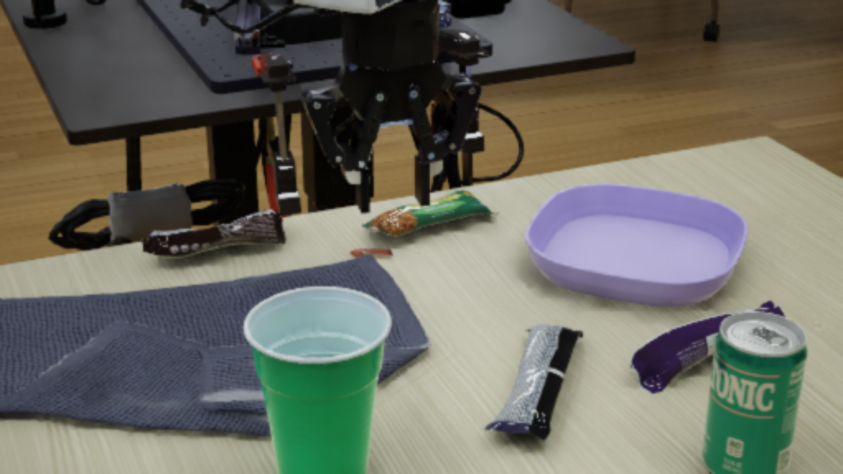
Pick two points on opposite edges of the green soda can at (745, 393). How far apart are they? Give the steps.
Real size ≈ 5.6 cm
Opposite edges: (709, 389), (799, 400)
Size in the image = √((799 − 709)² + (400 − 389)²) = 91 px
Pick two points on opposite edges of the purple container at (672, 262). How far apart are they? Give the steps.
Real size ≈ 18.1 cm
Opposite edges: (528, 226), (737, 261)
Size in the image = √((737 − 528)² + (261 − 226)²) = 212 px
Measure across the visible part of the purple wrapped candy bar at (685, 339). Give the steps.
Real size ≈ 3.2 cm
Opposite edges: (676, 327), (701, 360)
Size in the image = √((701 − 676)² + (360 − 327)²) = 41 px
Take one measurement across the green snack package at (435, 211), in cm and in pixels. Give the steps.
Real size ≈ 11.3 cm
Opposite edges: (363, 227), (480, 202)
Size in the image = √((480 − 363)² + (227 − 202)²) = 120 px
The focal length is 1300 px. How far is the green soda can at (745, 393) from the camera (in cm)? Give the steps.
Depth = focal length × real size / size in the image = 1300 × 5.6 / 91 = 80.0 cm
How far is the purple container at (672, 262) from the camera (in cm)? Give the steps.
Depth = focal length × real size / size in the image = 1300 × 18.1 / 212 = 111.0 cm
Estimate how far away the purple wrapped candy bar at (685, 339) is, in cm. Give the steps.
Depth = focal length × real size / size in the image = 1300 × 3.2 / 41 = 101.5 cm
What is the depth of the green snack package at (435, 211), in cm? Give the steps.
Depth = focal length × real size / size in the image = 1300 × 11.3 / 120 = 122.4 cm
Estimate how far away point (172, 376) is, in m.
0.966
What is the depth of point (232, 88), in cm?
126.6
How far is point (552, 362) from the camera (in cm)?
95.5
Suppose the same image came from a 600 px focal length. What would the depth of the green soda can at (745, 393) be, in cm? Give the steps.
Depth = focal length × real size / size in the image = 600 × 5.6 / 91 = 36.9 cm
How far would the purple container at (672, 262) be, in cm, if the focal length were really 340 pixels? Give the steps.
Depth = focal length × real size / size in the image = 340 × 18.1 / 212 = 29.0 cm
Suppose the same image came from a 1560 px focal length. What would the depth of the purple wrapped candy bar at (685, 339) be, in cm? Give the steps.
Depth = focal length × real size / size in the image = 1560 × 3.2 / 41 = 121.8 cm
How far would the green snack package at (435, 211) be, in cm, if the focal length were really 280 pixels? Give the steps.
Depth = focal length × real size / size in the image = 280 × 11.3 / 120 = 26.4 cm
